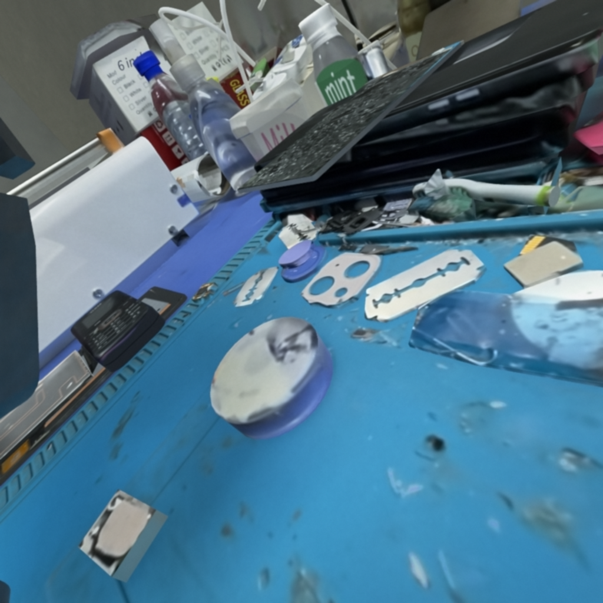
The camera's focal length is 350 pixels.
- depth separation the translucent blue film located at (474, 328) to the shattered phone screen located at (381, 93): 97 mm
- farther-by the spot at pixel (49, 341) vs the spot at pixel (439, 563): 238 mm
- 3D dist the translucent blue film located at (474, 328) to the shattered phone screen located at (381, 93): 162 mm
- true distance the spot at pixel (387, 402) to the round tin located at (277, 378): 36 mm
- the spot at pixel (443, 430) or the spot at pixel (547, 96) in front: the spot at pixel (443, 430)
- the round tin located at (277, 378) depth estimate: 118 mm
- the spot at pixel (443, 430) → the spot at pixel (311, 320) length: 78 mm
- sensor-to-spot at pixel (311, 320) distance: 158 mm
